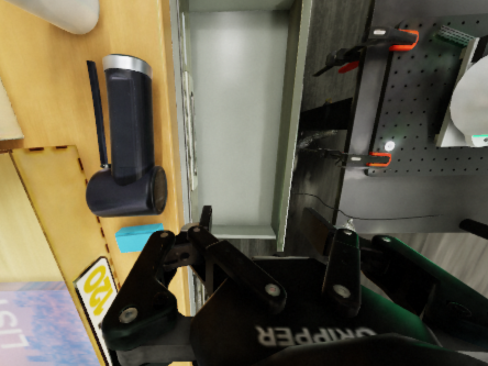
Of the spot at pixel <66, 220> and the spot at pixel <33, 214>, the one the claw is nearest to is the spot at pixel <66, 220>.
